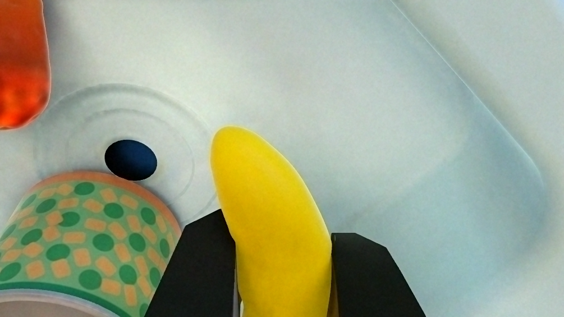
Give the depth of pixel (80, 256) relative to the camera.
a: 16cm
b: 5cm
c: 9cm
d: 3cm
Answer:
a
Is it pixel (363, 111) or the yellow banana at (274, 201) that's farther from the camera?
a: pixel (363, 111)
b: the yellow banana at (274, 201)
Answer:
a
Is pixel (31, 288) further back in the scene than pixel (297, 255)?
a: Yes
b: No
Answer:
a
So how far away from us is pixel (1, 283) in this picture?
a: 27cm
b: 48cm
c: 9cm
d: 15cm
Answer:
d
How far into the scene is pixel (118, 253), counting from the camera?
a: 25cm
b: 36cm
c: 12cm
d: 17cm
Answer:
d
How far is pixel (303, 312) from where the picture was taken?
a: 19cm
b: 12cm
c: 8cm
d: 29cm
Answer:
b
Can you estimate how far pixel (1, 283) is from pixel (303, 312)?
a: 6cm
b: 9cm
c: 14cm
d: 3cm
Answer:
b
